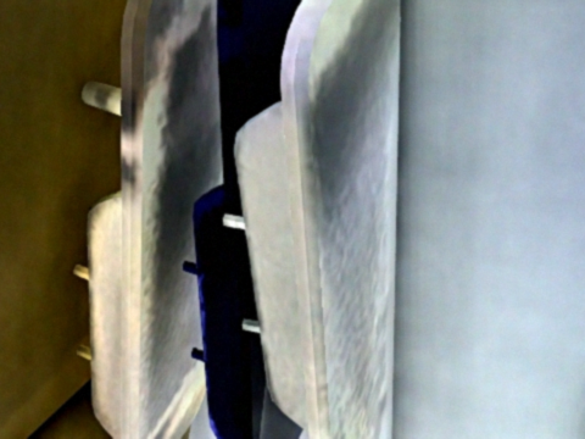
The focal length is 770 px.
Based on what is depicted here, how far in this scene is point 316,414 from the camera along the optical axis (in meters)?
0.115

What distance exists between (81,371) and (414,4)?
0.096 metres

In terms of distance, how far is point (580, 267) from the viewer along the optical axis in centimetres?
12.1

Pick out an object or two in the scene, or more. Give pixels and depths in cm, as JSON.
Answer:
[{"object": "white casing", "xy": [330, 67], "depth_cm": 9.7}]

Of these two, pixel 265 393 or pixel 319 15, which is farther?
pixel 265 393

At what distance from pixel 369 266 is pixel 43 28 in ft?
0.193

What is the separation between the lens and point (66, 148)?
0.389 feet

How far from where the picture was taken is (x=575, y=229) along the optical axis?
0.119 meters

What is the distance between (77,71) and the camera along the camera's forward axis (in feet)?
0.371

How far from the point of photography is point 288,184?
100 mm

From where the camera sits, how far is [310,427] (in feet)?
0.382

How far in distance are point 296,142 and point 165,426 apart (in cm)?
7.8

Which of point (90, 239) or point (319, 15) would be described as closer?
point (319, 15)

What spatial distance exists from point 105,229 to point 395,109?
1.92 inches

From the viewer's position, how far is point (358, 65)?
104 millimetres

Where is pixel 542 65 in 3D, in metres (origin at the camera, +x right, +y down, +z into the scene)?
(0.035, -0.022, 0.111)

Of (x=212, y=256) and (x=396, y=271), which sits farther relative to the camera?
(x=396, y=271)

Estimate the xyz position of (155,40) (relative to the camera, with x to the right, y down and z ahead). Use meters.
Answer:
(-0.019, -0.024, 0.104)
